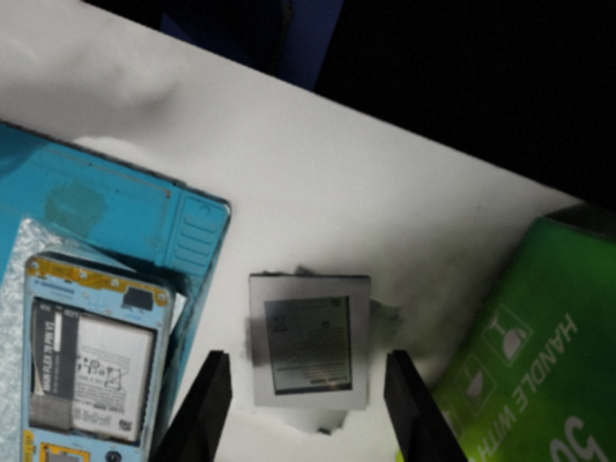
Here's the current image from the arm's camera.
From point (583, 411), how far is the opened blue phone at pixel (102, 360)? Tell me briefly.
It's about 0.21 m.

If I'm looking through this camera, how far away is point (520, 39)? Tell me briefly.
It's 0.80 m away.

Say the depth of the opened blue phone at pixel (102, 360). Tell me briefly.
Approximately 0.16 m.

